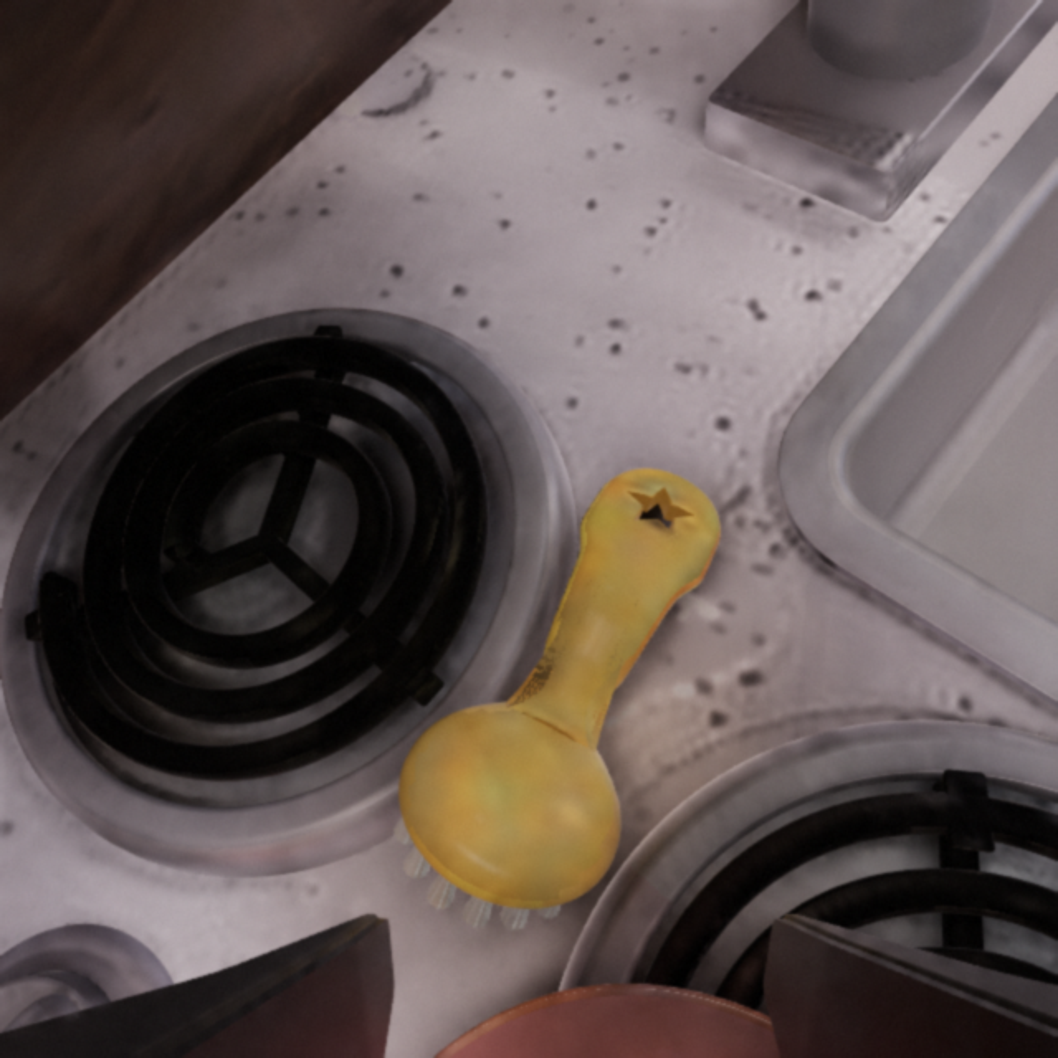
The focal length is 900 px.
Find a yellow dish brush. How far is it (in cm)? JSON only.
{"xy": [509, 794], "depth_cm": 14.6}
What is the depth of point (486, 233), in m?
0.24
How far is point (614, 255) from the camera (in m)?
0.23
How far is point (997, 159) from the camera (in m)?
0.22
